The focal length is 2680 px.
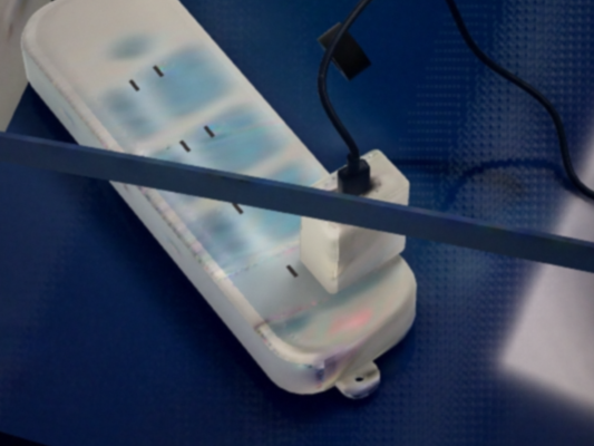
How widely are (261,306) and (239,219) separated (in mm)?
47

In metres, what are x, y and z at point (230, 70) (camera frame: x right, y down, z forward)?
(-0.031, -0.071, 1.261)

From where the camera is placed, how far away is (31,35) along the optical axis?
4.184ft

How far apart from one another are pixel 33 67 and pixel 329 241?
7.76 inches

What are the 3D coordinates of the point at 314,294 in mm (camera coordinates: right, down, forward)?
(8, 32, 1194)

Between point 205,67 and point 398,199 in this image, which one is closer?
point 398,199

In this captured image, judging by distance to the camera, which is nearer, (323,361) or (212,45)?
(323,361)

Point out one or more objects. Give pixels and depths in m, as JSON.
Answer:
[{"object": "black cable", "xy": [347, 54], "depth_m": 1.133}]

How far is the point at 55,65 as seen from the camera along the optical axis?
126.5cm

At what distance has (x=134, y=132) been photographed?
1.24 metres

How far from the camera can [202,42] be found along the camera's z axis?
127.0cm

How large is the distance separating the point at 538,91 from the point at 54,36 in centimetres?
23.1

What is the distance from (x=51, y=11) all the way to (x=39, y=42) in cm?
1.9

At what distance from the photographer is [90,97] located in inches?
49.39

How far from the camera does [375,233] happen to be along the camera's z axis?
1173 mm

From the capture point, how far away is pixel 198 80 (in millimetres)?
1258

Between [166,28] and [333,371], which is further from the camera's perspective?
[166,28]

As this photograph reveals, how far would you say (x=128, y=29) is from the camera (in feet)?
4.18
